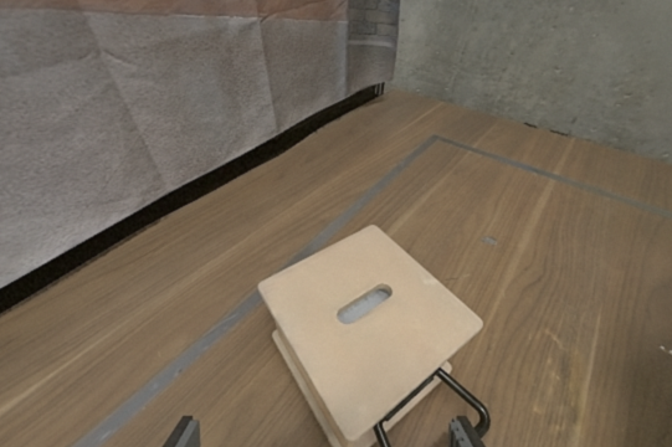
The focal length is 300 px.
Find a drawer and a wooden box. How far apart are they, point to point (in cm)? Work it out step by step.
Drawer: at (381, 436), depth ≈ 23.9 cm
Wooden box: at (337, 378), depth ≈ 22.3 cm
Offset across the image ≈ 6.7 cm
Depth offset = 23.9 - 22.3 = 1.6 cm
Distance = √(offset across the image² + depth offset²) = √(6.7² + 1.6²) = 6.9 cm
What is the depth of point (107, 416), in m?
0.30
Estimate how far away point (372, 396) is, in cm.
21.4
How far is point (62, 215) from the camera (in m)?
0.36
